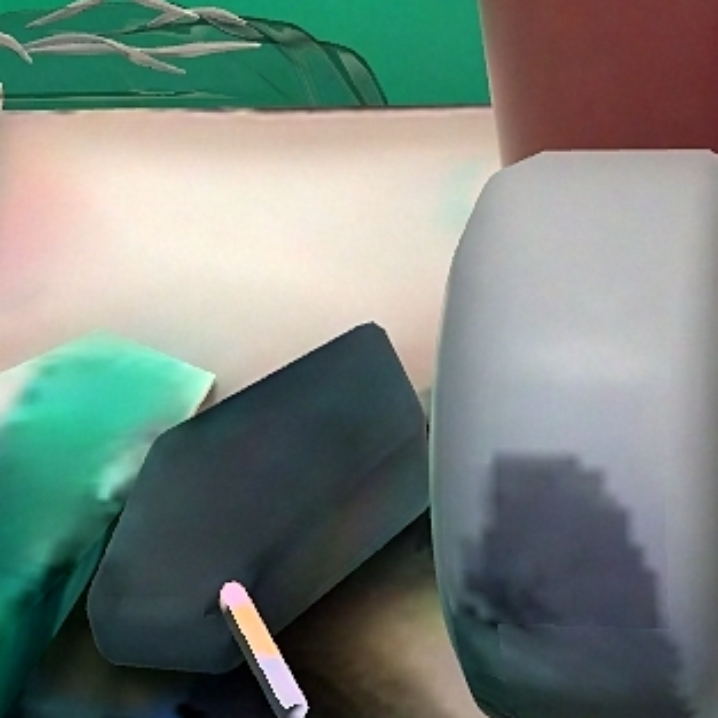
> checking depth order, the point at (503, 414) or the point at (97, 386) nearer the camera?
the point at (503, 414)
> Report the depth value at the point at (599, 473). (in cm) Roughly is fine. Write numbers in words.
twenty-eight centimetres
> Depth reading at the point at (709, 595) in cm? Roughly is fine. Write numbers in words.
twenty-eight centimetres
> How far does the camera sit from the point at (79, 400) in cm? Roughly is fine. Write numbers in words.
forty-six centimetres
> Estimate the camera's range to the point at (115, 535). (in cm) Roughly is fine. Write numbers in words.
forty-one centimetres
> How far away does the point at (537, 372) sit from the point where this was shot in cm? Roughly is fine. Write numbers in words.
twenty-eight centimetres
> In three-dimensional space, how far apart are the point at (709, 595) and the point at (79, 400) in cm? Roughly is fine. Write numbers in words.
twenty centimetres
